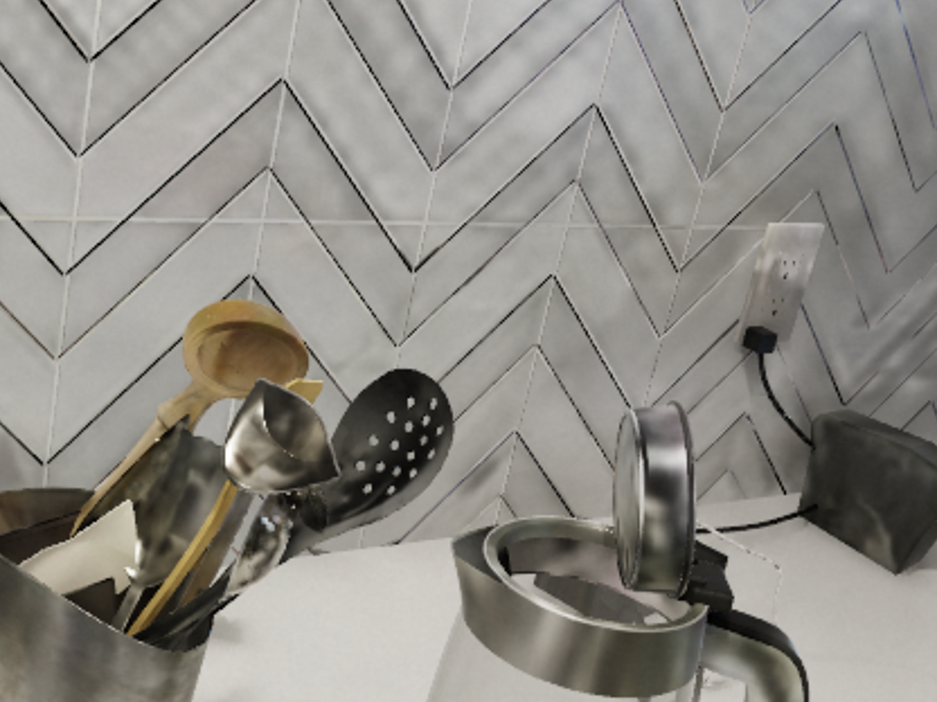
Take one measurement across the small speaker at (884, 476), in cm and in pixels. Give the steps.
Physical span: about 12.5 cm
Endpoints: (844, 542), (911, 434)
Span in pixels = sqrt((911 - 844)^2 + (542 - 434)^2) = 127 px
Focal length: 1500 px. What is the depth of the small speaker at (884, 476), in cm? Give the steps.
Depth = focal length * physical span / span in pixels = 1500 * 12.5 / 127 = 147.6 cm
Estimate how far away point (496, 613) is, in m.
0.79
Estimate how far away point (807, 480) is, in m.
1.55
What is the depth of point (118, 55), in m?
1.00
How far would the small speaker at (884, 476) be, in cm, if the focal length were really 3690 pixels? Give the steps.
Depth = focal length * physical span / span in pixels = 3690 * 12.5 / 127 = 363.2 cm
